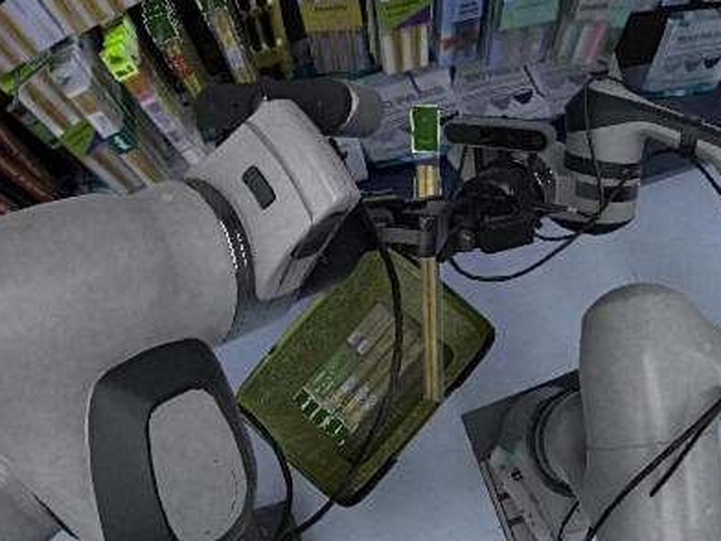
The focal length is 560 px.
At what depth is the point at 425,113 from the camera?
0.439m

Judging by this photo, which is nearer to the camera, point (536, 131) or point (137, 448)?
point (137, 448)

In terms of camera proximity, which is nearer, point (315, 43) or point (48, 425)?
point (48, 425)

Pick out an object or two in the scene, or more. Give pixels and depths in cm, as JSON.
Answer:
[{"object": "green chopstick pack", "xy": [434, 363], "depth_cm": 52.5}, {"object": "family chopstick packs", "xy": [337, 0], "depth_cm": 62.7}]

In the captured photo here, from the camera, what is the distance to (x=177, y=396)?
20.8 centimetres

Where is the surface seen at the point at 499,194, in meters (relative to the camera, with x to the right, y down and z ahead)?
(0.142, -0.079, 0.559)

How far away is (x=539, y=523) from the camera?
26.29 inches

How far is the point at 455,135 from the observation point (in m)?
0.588

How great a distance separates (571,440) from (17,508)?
45.5 cm

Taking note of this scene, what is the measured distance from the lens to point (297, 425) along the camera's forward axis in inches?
44.90

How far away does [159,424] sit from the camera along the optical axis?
0.653 ft

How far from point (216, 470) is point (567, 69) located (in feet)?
3.170

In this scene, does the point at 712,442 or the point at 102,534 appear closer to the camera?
the point at 102,534

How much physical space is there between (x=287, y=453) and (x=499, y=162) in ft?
2.073

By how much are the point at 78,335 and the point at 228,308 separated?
0.077 meters

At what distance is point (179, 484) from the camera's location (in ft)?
0.666

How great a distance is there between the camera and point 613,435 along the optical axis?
366 mm

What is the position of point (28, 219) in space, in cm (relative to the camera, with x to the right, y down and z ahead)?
(-12.9, -2.0, 19.1)
